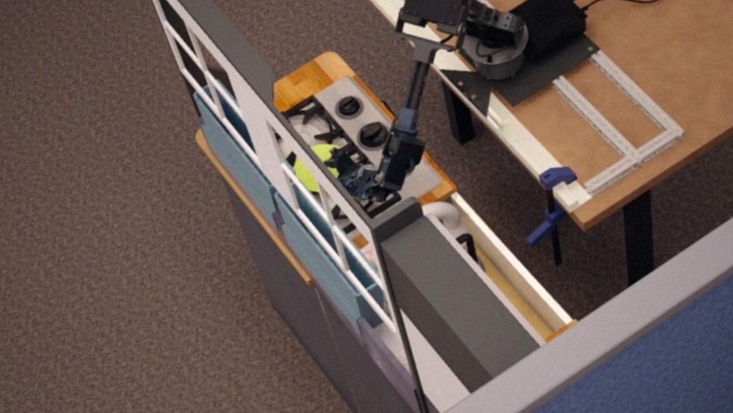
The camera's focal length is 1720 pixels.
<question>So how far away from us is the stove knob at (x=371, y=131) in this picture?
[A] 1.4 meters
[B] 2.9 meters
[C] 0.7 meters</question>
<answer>B</answer>
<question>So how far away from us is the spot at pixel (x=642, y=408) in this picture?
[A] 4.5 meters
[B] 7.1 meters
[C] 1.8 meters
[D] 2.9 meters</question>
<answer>C</answer>
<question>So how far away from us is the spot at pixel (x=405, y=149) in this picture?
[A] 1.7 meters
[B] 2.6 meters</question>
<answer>B</answer>
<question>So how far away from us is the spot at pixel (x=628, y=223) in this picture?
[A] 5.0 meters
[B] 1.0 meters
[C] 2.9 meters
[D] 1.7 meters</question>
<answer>C</answer>
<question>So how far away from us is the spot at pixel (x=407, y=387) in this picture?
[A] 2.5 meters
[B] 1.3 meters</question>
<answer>A</answer>
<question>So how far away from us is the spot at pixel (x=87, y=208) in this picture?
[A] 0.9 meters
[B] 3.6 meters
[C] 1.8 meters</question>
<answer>B</answer>
